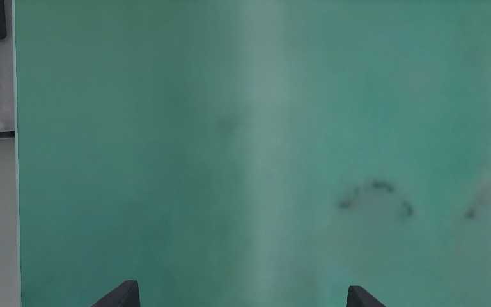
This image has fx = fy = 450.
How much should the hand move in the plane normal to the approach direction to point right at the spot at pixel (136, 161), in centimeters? 6.5 cm to the left, then 2.9 cm down
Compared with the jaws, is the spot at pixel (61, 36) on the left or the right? left
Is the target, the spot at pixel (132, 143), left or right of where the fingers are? left
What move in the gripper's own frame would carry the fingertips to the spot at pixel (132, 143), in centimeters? 6.8 cm to the left, then 2.0 cm down, then 15.2 cm forward
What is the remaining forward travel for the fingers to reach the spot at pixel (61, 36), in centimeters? 17.7 cm
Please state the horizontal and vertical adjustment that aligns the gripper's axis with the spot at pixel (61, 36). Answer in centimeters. 11.0 cm to the left, then 3.8 cm up
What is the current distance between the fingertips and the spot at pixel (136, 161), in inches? 6.5 in
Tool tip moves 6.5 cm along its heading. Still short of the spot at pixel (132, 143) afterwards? yep
